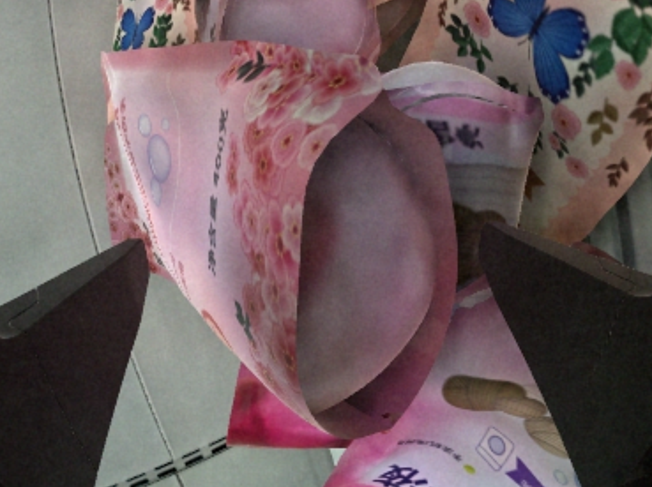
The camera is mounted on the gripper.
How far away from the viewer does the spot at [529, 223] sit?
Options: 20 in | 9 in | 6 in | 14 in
6 in
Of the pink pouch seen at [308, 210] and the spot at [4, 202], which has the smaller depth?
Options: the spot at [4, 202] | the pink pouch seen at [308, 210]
the pink pouch seen at [308, 210]
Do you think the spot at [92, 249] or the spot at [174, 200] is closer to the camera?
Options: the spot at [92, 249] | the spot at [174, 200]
the spot at [174, 200]
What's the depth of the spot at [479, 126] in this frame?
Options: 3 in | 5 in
5 in
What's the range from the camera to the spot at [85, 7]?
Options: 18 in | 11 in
11 in
